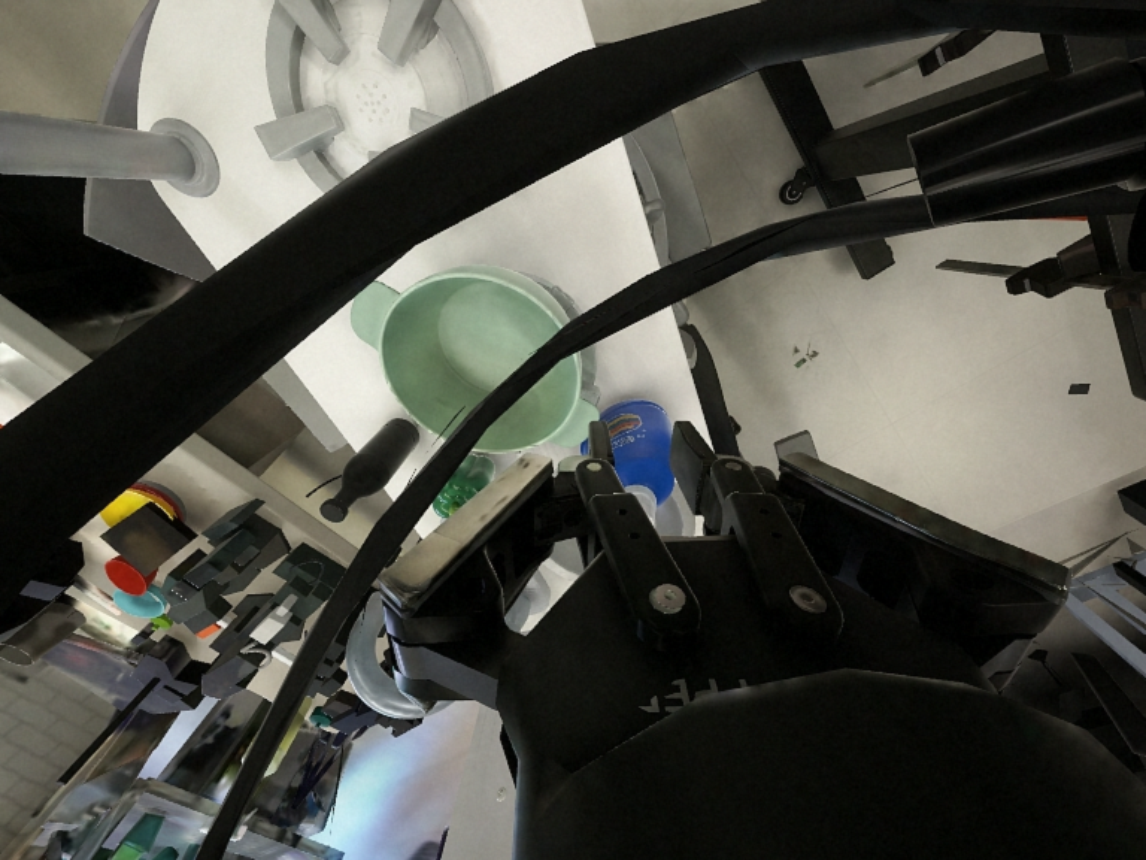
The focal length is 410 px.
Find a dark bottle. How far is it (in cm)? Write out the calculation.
Pixel: (354, 487)
Endpoints: (353, 456), (384, 486)
Span in the image = √((384 - 353)² + (486 - 456)²) = 43 px
Physical span ≈ 3.0 cm
Depth = focal length · physical span / span in the image = 410 · 3.0 / 43 = 28.6 cm
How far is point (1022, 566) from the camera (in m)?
0.081
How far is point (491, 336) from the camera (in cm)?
27.7
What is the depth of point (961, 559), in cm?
8.7
